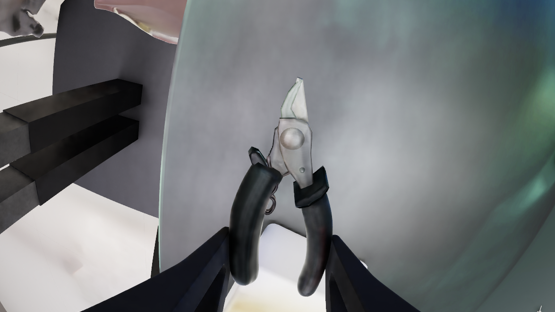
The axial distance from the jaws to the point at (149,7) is 7.1 in.
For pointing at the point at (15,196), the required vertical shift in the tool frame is down.
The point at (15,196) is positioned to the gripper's left.
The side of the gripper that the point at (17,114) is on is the left.
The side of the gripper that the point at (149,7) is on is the left.
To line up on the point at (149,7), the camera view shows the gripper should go up.
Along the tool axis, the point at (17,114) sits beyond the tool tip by 6.8 in.
